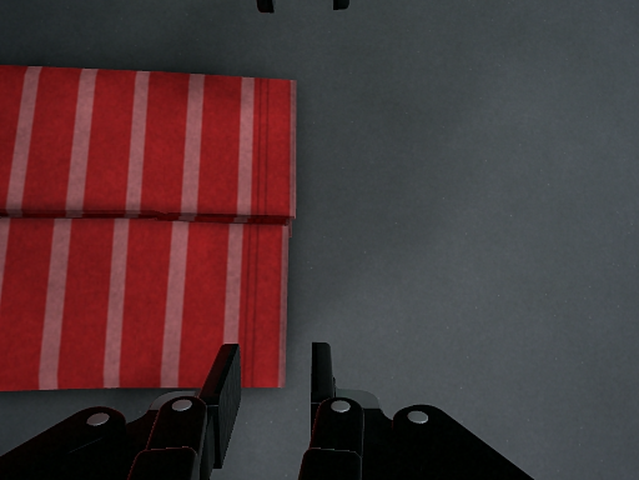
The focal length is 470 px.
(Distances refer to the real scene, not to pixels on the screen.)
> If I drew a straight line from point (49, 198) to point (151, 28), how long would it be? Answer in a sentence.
It comes to 10.8 centimeters.
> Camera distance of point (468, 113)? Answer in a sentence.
That's 26.9 centimeters.
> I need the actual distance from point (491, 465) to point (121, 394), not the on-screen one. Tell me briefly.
About 17.3 centimeters.
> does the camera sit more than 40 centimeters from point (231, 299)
no
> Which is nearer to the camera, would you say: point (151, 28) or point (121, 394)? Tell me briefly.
Point (121, 394), I think.
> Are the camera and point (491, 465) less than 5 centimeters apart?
no
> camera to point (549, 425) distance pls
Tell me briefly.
Roughly 23.6 centimeters.
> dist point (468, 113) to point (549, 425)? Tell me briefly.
approx 17.0 centimeters
